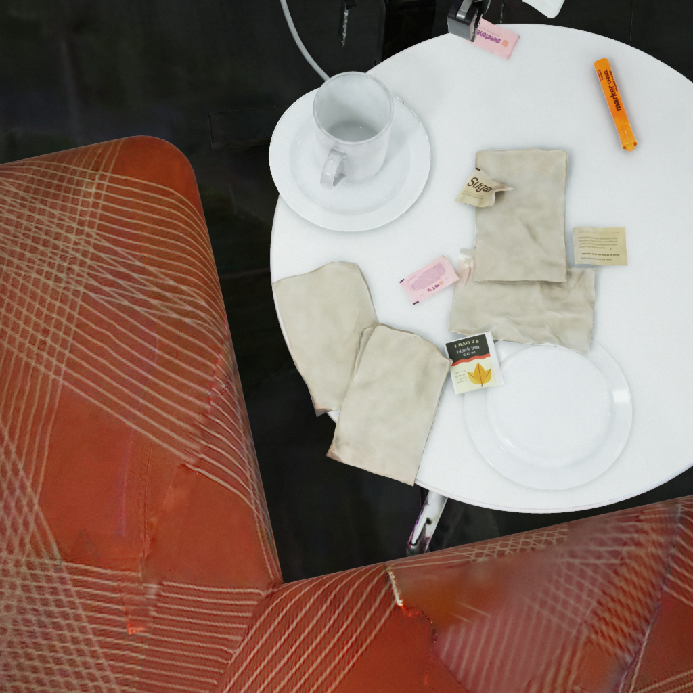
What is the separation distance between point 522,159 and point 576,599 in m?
0.560

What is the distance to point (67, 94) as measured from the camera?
8.723ft

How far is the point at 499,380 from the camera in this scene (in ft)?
5.676

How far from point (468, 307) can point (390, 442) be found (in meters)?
0.185

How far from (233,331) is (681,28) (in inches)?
38.05

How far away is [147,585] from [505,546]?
0.456m

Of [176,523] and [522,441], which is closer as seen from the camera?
[522,441]

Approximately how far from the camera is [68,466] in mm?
1981

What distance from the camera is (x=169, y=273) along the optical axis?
206.1 centimetres

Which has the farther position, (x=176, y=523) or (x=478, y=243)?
(x=176, y=523)

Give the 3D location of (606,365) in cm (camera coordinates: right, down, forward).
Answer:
(29.5, 2.1, 175.2)

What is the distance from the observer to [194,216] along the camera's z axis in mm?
2105

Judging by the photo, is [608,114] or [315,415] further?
[315,415]

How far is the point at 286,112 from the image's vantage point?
1830 millimetres

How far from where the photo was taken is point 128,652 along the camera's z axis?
1.912 m

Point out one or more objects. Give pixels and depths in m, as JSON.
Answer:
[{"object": "brown sugar packet", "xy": [480, 193], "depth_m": 1.807}, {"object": "white plate", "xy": [533, 427], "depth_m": 1.718}, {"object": "beige napkin", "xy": [375, 417], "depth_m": 1.727}, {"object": "white cup", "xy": [361, 112], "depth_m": 1.807}, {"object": "pink packet", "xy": [486, 38], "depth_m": 1.876}]

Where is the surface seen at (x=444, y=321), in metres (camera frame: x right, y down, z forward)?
(0.113, -0.028, 1.771)

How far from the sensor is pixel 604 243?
5.892 ft
